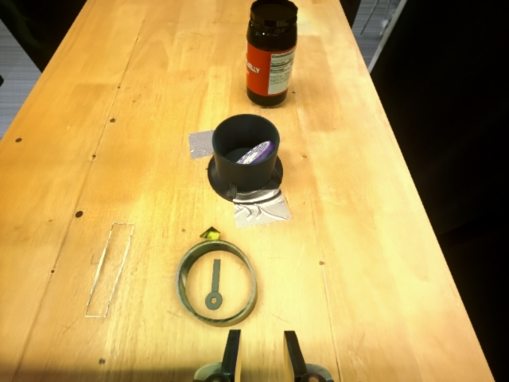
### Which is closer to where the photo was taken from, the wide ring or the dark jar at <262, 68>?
wide ring

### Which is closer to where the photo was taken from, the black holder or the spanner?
spanner

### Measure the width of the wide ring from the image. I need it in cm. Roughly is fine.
9

